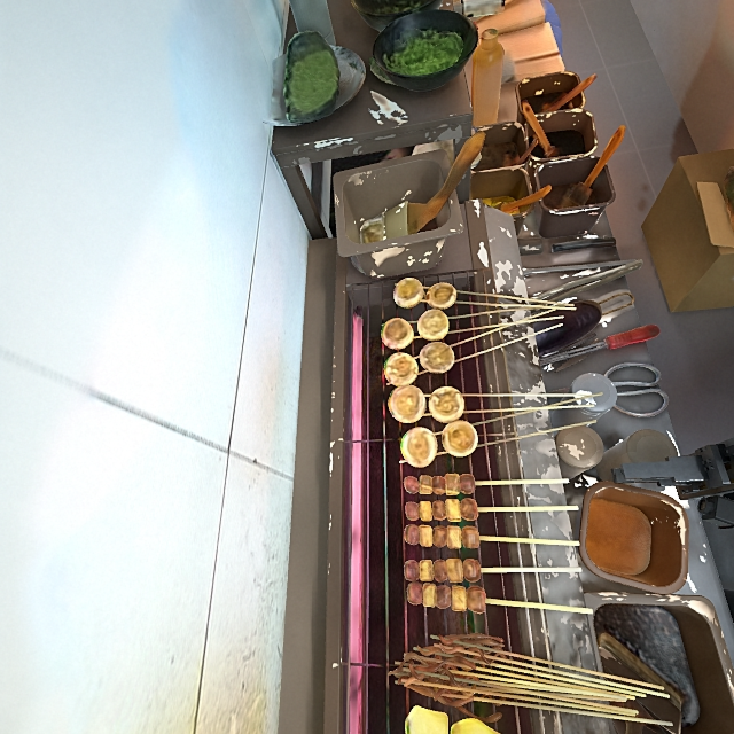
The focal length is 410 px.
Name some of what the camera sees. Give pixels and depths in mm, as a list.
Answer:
- rectangular container (416, 180): 634 mm
- orange sauce tub (623, 514): 628 mm
- green herb bowl (438, 80): 562 mm

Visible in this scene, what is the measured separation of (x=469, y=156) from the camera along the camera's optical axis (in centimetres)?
51.0

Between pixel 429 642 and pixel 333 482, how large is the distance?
282mm

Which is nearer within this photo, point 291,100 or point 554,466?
point 554,466

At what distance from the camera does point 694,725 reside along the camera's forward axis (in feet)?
1.706

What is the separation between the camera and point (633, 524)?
62.0 centimetres

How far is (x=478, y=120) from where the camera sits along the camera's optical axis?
99.7 cm

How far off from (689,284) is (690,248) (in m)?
0.123

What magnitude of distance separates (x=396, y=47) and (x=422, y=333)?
0.435 meters

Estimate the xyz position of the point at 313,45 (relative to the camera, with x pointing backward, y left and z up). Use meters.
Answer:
(-0.634, 0.082, 0.494)

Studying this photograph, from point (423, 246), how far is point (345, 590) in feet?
1.513

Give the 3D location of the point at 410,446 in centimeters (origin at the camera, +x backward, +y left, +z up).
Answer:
(-50.7, -5.3, -9.8)

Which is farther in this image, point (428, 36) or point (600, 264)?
point (600, 264)

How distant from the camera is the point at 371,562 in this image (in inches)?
25.32

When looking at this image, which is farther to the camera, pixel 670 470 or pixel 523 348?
pixel 523 348

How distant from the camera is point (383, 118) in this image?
597 millimetres

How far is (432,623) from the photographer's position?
0.597m

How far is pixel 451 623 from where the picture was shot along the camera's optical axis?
593 millimetres
